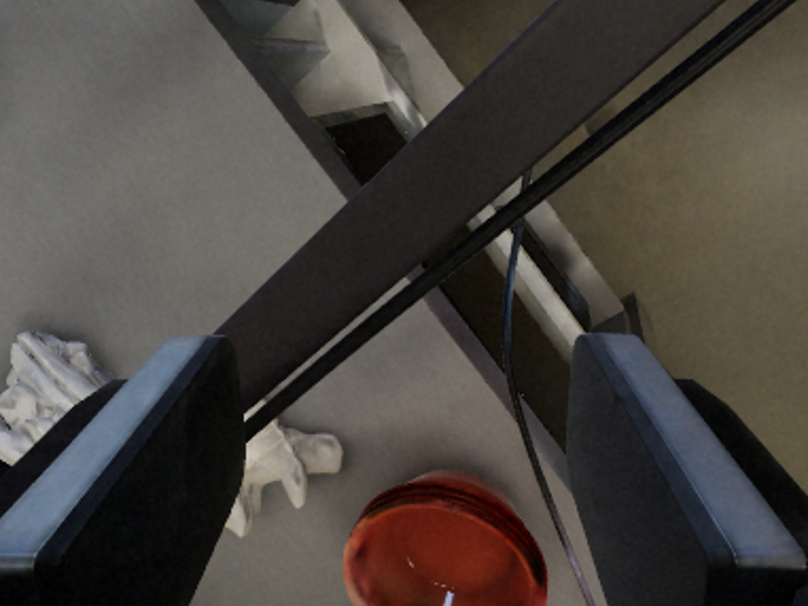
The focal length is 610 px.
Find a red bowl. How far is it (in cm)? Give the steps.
Pixel: (476, 585)
Endpoints: (343, 574), (538, 574)
Size in pixels = 538 - 343 = 195 px
Real size ≈ 15.3 cm
Depth = focal length * real size / size in pixels = 610 * 15.3 / 195 = 47.9 cm
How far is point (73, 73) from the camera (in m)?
0.492
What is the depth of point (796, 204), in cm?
124.0
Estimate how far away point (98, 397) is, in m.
0.065
